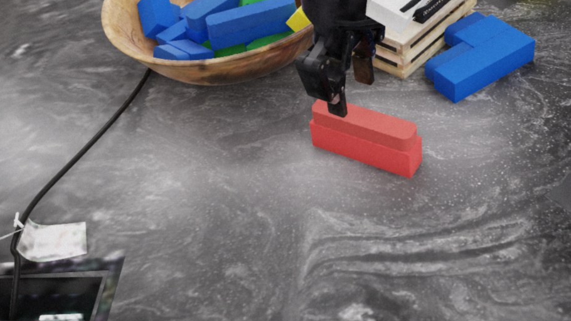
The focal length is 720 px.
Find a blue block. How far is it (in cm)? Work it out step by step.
Position in the image: (224, 31)
Opposite edges: (247, 4), (257, 38)
Span in the image = √((257 − 247)² + (38 − 4)²) = 35 px
Physical span ≈ 4.8 cm
Distance = focal length × physical span ÷ span in the image = 720 × 4.8 ÷ 35 = 98.7 cm
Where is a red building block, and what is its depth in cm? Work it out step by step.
Position in the image: (366, 143)
Opposite edges: (313, 117), (422, 154)
Span in the image = √((422 − 313)² + (154 − 117)²) = 115 px
Physical span ≈ 13.0 cm
Distance = focal length × physical span ÷ span in the image = 720 × 13.0 ÷ 115 = 81.4 cm
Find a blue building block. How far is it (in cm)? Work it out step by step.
Position in the image: (493, 57)
Opposite edges: (434, 86), (526, 34)
Span in the image = √((526 − 434)² + (86 − 34)²) = 106 px
Physical span ≈ 13.3 cm
Distance = focal length × physical span ÷ span in the image = 720 × 13.3 ÷ 106 = 90.3 cm
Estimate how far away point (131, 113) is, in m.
0.97
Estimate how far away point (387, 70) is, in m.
0.94
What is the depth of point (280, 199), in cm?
81.2
